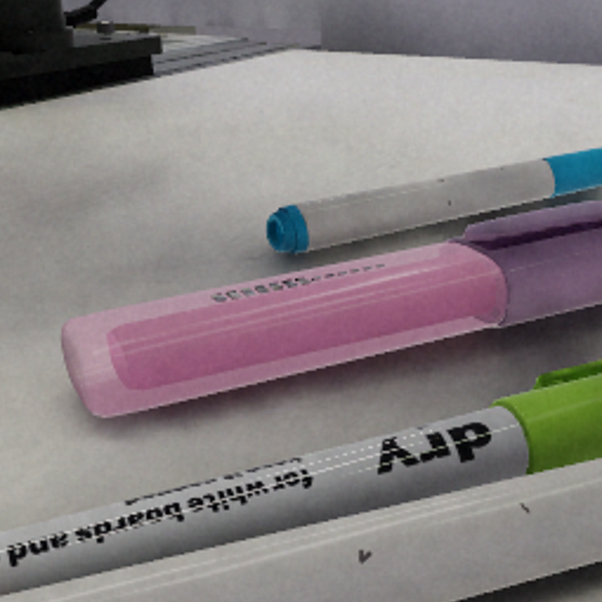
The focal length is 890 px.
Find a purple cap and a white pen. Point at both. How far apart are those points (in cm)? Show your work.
Purple cap: at (598, 241), depth ~ 18.0 cm
White pen: at (326, 220), depth ~ 21.9 cm
Difference across the image ~ 6.0 cm
Depth difference = 21.9 - 18.0 = 3.9 cm
Straight-line distance = sqrt(difference across the image**2 + depth difference**2) = sqrt(6.0**2 + 3.9**2) = 7.2 cm
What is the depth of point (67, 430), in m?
0.138
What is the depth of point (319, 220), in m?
0.218
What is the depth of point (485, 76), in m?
0.548
